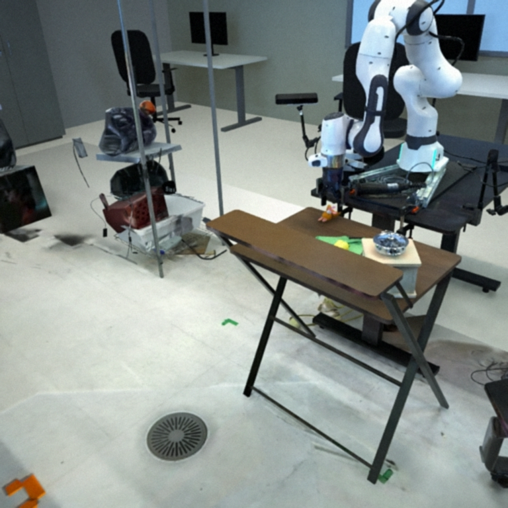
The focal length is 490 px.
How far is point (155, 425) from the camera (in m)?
1.932
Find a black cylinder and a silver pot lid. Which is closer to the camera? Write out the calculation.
Black cylinder: pixel (361, 190), depth ≈ 188.7 cm
Silver pot lid: pixel (397, 241), depth ≈ 139.0 cm
Compare the depths: 139.0 < 188.7
Answer: silver pot lid
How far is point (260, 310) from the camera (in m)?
2.580
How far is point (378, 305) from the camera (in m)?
1.369
